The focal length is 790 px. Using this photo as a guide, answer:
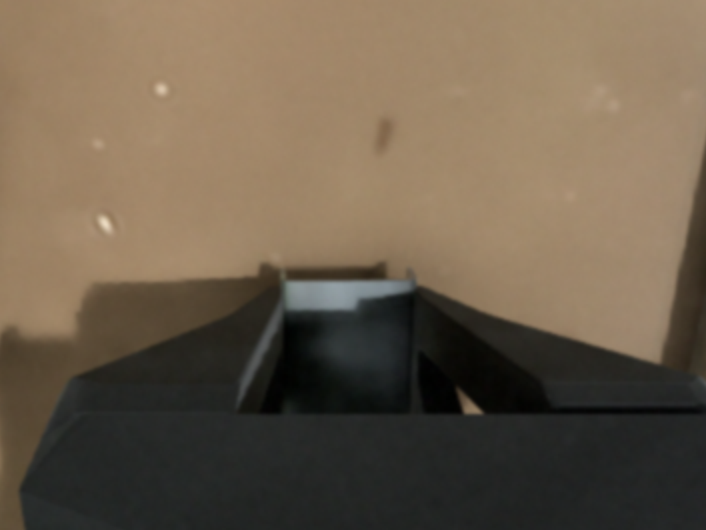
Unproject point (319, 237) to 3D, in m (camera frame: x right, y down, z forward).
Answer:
(-0.008, -0.006, 0.173)

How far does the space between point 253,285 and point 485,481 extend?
0.11 metres

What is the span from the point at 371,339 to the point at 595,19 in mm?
80

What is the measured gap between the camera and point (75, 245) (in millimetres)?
171

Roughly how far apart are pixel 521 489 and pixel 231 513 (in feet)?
0.09

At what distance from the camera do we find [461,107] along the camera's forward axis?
16.7 centimetres

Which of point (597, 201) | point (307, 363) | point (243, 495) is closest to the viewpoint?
point (243, 495)

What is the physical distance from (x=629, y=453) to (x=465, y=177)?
10.2 centimetres

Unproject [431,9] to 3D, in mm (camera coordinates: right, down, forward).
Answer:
(16, -52, 161)

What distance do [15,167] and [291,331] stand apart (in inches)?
2.81

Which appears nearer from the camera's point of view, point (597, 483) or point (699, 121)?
point (597, 483)

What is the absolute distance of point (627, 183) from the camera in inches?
6.83

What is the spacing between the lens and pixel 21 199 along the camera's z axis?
0.551 feet

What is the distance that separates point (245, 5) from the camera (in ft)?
0.52

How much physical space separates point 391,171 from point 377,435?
101 mm

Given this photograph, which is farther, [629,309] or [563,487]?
[629,309]

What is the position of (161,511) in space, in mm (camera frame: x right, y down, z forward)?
(-17, 22, 70)

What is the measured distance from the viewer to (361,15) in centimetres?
16.1

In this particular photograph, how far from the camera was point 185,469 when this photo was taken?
7.3 cm

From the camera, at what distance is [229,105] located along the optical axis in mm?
165

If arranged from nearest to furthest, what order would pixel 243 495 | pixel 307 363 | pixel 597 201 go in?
pixel 243 495 < pixel 307 363 < pixel 597 201

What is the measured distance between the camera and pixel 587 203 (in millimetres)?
174

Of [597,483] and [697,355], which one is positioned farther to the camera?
[697,355]
